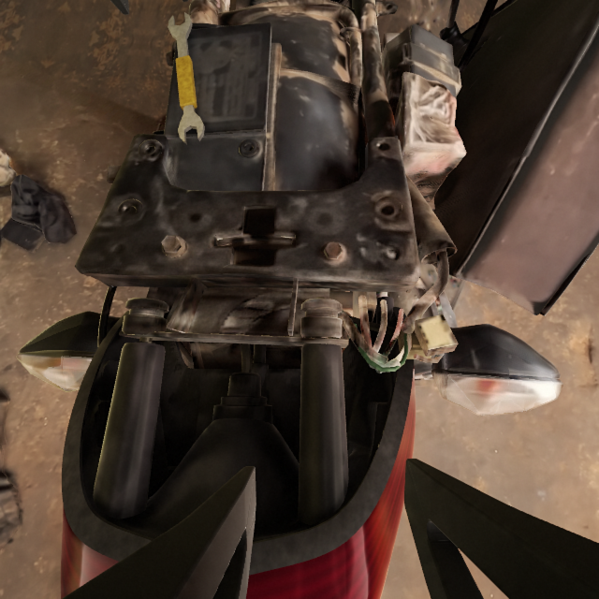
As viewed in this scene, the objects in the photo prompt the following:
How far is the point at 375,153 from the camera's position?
0.690 feet

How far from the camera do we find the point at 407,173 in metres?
0.27

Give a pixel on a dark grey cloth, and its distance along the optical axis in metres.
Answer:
(42, 211), 1.026 metres

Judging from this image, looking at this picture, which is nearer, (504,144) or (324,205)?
(324,205)

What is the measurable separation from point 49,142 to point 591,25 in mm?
1492

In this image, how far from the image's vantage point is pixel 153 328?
0.491ft

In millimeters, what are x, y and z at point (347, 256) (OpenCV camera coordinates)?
(27, -24, 171)

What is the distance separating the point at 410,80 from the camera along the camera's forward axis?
24.2 centimetres

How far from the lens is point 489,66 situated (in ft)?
1.26

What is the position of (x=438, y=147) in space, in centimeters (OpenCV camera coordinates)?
(10.4, -11.4, 23.2)

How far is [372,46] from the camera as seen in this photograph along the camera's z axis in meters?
0.31

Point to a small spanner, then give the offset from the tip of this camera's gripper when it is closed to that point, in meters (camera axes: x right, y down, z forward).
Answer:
(179,32), offset (-0.108, -0.273, 0.170)

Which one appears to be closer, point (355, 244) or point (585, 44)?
point (355, 244)

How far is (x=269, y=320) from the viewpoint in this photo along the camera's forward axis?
0.569ft

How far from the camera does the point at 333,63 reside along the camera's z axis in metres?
0.29

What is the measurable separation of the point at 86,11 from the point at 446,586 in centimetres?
193.9

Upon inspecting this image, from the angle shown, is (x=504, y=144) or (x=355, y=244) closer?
(x=355, y=244)

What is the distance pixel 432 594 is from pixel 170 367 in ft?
0.66

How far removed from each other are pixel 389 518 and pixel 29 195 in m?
1.32
